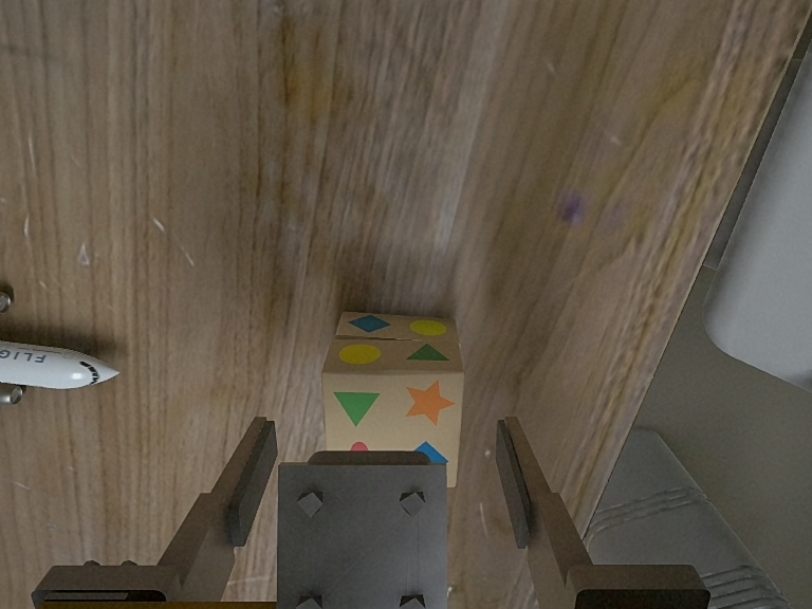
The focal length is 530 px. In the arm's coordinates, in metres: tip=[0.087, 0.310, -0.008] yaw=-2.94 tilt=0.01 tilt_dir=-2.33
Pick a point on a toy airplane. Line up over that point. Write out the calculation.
Toy airplane: at (47, 373)
Where the gripper would land: (386, 428)
Error right in the picture ~ -0.135 m
Error up in the picture ~ 0.008 m
Picture right, in the arm's axes = (cos(yaw), sin(yaw)) = (cos(-2.94), sin(-2.94)) = (-0.980, -0.200)
Picture up, in the arm's axes = (-sin(yaw), cos(yaw)) = (0.200, -0.980)
Move = error right * picture right + error up * picture up = -0.135 * (-0.980, -0.200) + 0.008 * (0.200, -0.980) = (0.134, 0.019) m
Goal = tip + move = (0.087, 0.310) + (0.134, 0.019) = (0.221, 0.329) m
Length of the move = sqrt(0.134**2 + 0.019**2) = 0.135 m
Already lined up (within 0.02 m)? 0.135 >= 0.02, so no
